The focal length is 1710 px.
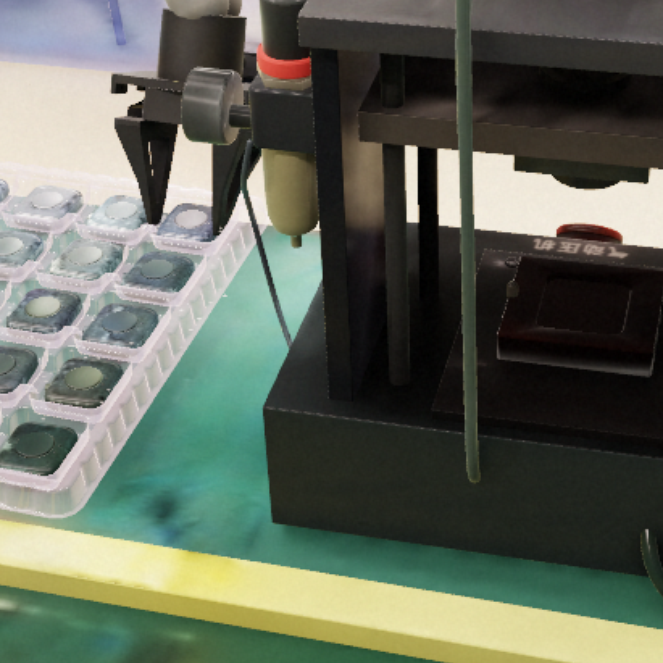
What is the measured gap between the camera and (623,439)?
2.750ft

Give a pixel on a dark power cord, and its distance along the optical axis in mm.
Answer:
(652,555), 854 mm

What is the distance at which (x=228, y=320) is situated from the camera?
109.0cm

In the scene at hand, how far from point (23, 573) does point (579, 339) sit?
1.040 ft

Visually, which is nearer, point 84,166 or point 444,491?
point 444,491

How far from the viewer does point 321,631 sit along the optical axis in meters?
0.874

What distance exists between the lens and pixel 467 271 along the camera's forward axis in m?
0.764

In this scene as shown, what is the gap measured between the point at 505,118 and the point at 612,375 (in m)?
0.166

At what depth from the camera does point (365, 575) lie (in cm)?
89.9

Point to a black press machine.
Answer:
(576, 357)

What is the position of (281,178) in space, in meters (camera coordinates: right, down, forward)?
(-0.026, -0.079, 0.877)

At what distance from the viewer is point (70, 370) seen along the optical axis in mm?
1033

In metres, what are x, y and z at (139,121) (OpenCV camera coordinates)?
(-0.126, -0.138, 1.126)

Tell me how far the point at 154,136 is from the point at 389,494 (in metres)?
0.371

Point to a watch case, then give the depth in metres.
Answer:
(16,252), 1.141 metres

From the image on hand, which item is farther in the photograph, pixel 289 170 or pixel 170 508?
pixel 170 508

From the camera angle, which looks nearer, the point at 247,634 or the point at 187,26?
the point at 247,634

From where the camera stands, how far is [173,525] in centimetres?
93.7

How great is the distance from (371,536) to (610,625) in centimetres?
13.4

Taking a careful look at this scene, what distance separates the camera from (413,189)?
2.629 metres
